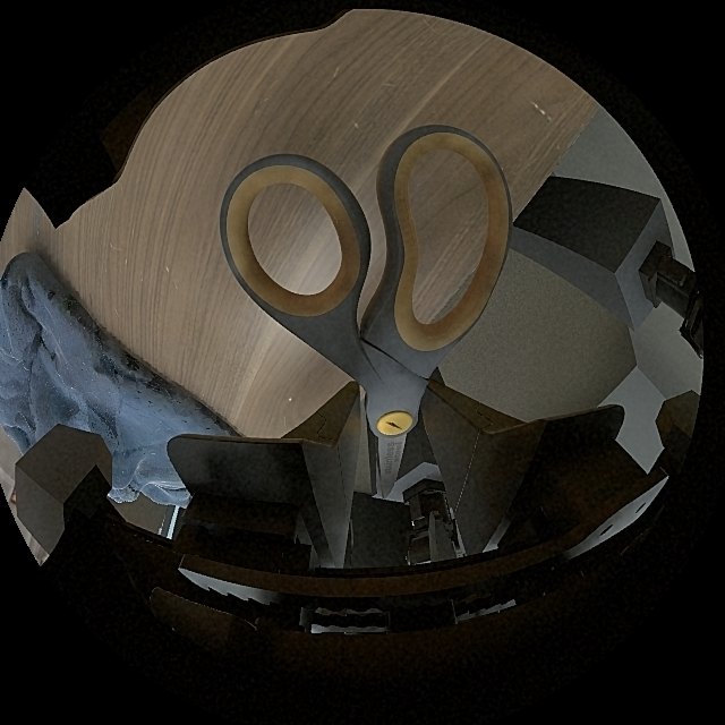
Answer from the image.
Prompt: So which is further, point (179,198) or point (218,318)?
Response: point (218,318)

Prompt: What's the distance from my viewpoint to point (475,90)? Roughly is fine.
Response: around 10 centimeters

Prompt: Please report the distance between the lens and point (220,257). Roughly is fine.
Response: around 17 centimeters

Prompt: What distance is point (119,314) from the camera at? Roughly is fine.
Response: around 19 centimeters

